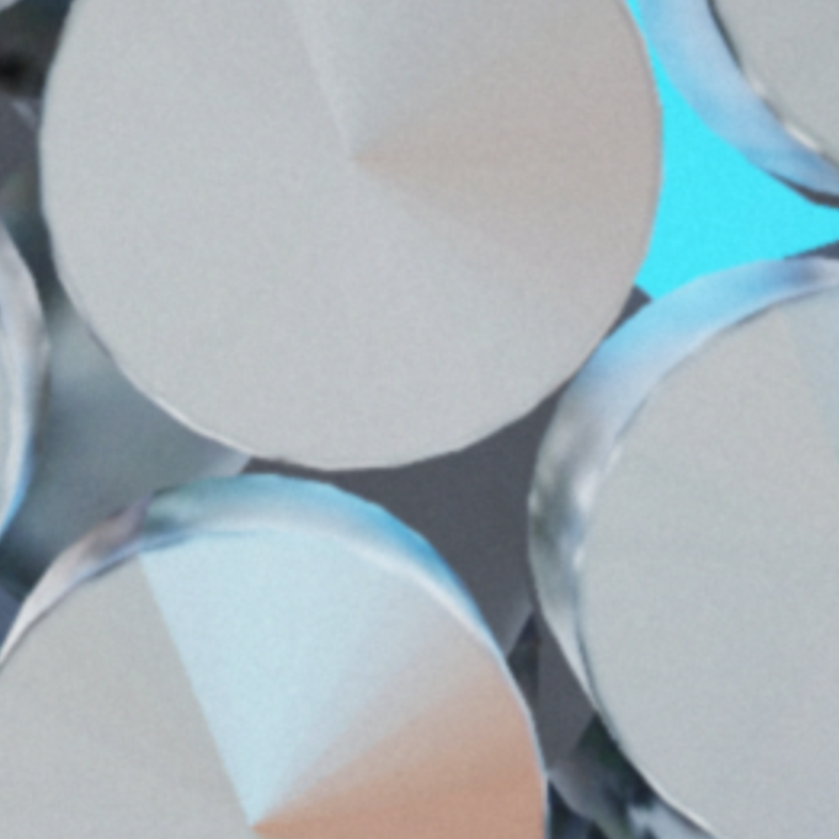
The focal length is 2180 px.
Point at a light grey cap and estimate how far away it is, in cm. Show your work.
Location: (363, 264)
Edge pixels: (36, 152), (662, 152)
Apparent size = 662 − 36 = 626 px
True size ≈ 2.8 cm
Distance from the camera = focal length × true size ÷ apparent size = 2180 × 2.8 ÷ 626 = 9.8 cm
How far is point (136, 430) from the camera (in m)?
0.116
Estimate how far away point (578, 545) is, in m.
0.100
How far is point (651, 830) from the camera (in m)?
0.125
